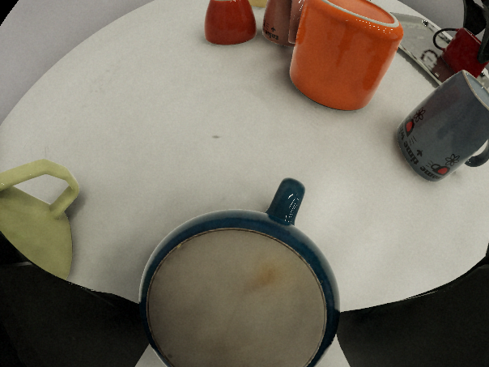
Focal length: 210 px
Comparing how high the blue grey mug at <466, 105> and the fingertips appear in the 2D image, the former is higher.
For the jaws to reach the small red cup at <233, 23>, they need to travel 0.9 in to the left, 8.8 in up and 5.0 in forward.
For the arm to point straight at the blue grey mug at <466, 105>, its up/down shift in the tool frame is 4.4 in up.
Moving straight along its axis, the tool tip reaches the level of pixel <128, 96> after 4.5 in.
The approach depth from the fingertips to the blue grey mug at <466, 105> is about 0.7 in.
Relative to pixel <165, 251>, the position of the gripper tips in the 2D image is lower.
